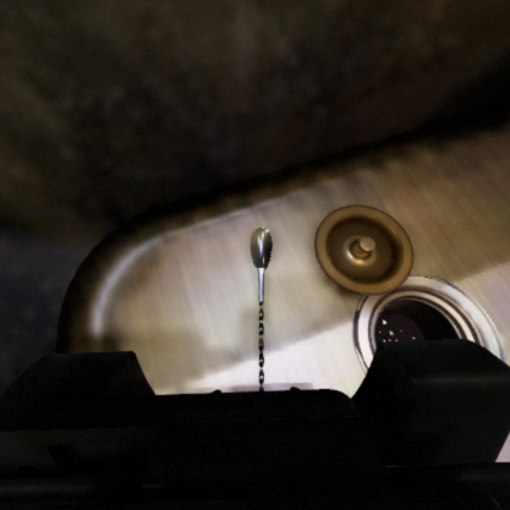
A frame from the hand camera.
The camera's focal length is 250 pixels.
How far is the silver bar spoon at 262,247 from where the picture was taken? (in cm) The camera is 21.9 centimeters from the silver bar spoon at 262,247.
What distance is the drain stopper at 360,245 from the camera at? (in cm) 20.0 centimeters.
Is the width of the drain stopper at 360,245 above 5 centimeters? Yes.
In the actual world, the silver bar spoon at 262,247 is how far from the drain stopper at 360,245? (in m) My estimate is 0.081 meters.
